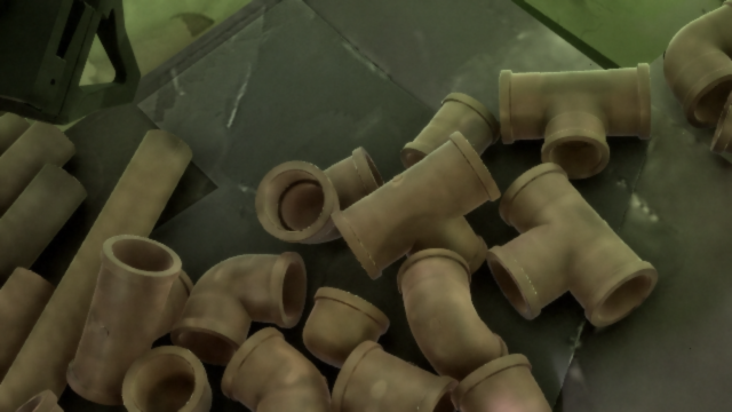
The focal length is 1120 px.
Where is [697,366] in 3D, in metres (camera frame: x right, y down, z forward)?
(0.140, 0.068, 0.475)

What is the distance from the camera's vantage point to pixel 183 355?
19.27 inches

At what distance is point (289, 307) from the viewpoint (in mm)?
522

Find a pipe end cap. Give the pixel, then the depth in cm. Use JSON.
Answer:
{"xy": [342, 329], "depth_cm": 48.1}

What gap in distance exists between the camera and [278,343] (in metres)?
0.48

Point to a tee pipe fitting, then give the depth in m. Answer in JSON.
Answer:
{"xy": [578, 111], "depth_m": 0.518}

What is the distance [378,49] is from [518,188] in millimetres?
145

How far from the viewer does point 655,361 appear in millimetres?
480

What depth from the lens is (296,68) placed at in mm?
609

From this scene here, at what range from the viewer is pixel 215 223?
0.56 meters

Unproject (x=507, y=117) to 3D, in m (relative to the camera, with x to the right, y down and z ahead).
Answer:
(0.067, -0.042, 0.530)

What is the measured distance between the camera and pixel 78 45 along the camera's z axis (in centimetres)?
41.7

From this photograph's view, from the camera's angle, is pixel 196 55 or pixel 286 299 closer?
pixel 286 299

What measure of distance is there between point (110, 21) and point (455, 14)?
224mm

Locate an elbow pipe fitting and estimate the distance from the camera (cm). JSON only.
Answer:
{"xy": [248, 284], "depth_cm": 50.2}

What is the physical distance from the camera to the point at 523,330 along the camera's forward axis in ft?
1.64

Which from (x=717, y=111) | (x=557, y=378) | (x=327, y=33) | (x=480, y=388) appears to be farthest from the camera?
(x=327, y=33)

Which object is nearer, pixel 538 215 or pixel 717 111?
pixel 538 215

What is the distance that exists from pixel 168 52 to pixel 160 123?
0.09m

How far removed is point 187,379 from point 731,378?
238 mm
